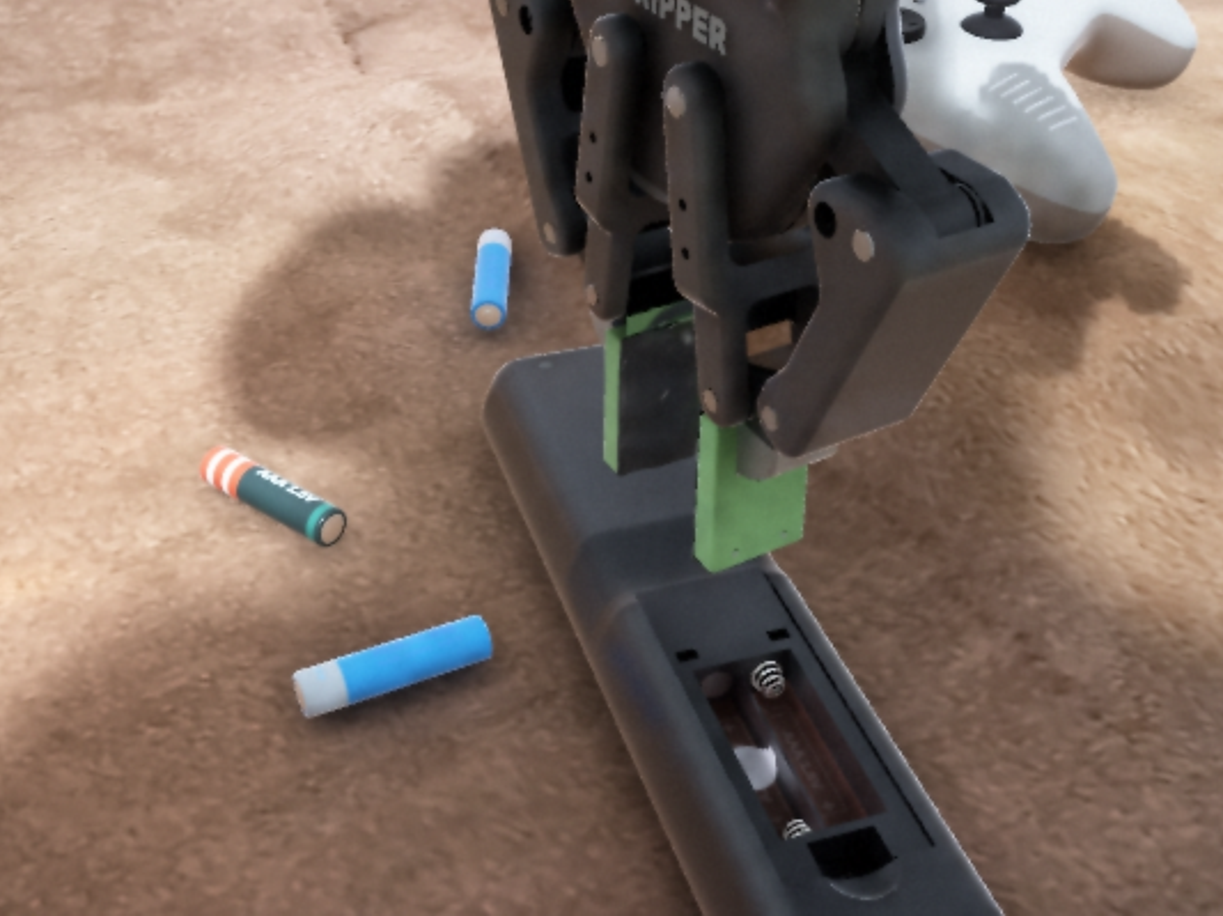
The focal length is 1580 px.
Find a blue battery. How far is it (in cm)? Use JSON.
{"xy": [423, 648], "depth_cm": 34.8}
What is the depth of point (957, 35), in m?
0.48
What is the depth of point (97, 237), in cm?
51.8
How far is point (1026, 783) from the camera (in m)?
0.33
